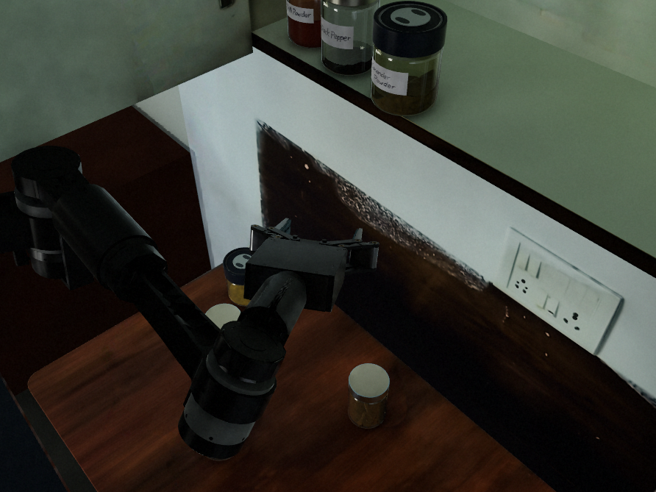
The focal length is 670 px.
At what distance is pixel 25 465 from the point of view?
1.172 ft

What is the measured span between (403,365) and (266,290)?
840mm

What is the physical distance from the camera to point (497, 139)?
774 mm

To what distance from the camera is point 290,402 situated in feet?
4.373

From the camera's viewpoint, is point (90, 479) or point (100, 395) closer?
point (90, 479)

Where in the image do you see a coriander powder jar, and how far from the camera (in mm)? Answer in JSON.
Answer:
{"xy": [409, 79], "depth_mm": 768}

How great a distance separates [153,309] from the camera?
1.989 feet

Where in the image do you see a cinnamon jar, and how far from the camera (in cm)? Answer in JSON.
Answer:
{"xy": [358, 410], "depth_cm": 124.9}

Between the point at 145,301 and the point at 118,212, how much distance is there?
11.3cm

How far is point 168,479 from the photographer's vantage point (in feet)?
3.995

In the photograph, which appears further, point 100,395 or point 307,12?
point 100,395

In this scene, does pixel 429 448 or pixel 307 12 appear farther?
pixel 429 448

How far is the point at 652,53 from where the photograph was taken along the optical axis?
83.4cm

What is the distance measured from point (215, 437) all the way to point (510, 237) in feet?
2.605

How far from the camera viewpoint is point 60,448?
6.573 feet

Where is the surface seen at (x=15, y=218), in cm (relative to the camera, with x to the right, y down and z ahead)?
(-35.2, -3.1, 75.1)

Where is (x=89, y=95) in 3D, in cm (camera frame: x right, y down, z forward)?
(-29.7, -18.6, 83.2)

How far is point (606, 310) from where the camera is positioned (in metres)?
1.107

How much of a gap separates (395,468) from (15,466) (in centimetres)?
96.9
